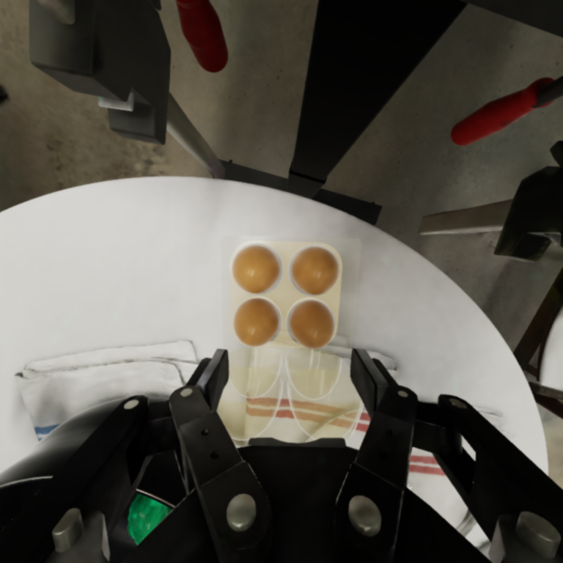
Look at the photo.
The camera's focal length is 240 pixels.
What do the fingertips have to move, sideways, up/down and forward/back, to reach the egg at (254, 328)?
Answer: left 2.7 centimetres / up 0.1 centimetres / forward 3.9 centimetres
How far must I push the gripper forward so the fingertips line up with pixel (306, 327)?
Answer: 4.3 centimetres
How far must I translate sideways so my jaws align with pixel (306, 327)?
Answer: right 1.5 centimetres
fingertips to pixel (400, 54), full move in tool frame pls
Answer: right 6.5 centimetres / up 17.8 centimetres / forward 2.1 centimetres
